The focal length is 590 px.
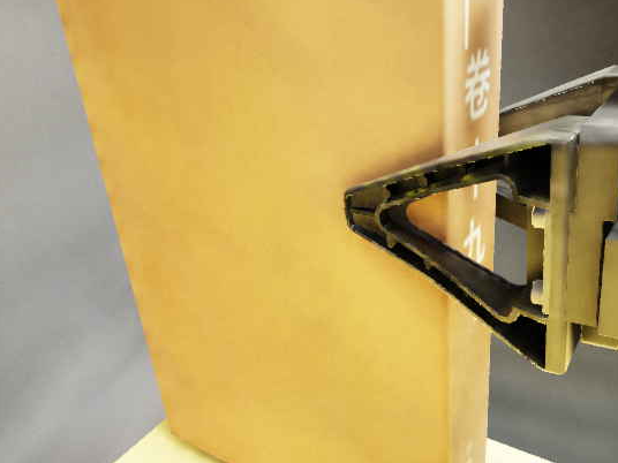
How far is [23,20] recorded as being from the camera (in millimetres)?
446

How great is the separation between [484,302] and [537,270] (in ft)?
0.054

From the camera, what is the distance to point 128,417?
82.0 cm

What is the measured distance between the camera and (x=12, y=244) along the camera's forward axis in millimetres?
502

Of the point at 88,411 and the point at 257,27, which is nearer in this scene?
the point at 257,27

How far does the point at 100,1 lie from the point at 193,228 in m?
0.091

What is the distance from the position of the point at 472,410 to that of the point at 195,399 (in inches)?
5.65

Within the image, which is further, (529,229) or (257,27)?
(257,27)

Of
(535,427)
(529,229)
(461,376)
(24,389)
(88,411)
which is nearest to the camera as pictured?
(529,229)

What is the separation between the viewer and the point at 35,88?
1.536 feet

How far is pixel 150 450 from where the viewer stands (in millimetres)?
334

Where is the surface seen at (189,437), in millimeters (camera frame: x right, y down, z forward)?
(-64, 111, 323)

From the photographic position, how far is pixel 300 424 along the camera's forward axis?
257mm

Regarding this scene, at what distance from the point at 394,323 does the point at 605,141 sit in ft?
0.329

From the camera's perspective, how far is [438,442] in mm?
210

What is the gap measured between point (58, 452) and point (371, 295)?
595 mm

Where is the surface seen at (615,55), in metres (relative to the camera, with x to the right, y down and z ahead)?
(0.304, -0.175, 0.571)

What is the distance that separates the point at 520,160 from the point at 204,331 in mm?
173

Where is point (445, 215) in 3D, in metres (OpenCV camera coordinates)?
(0.040, -0.005, 0.171)

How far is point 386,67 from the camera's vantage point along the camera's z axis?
0.535 ft

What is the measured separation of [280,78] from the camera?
0.187m

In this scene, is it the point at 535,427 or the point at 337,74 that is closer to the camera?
the point at 337,74

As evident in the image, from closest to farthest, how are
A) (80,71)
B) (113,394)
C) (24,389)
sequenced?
(80,71)
(24,389)
(113,394)
